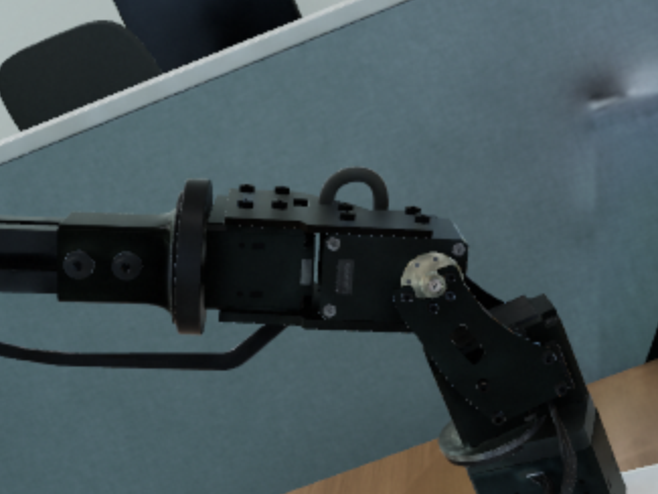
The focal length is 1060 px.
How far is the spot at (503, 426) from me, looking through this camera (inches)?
14.1 inches
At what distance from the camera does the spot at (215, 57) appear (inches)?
30.8 inches
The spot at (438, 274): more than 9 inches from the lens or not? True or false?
True
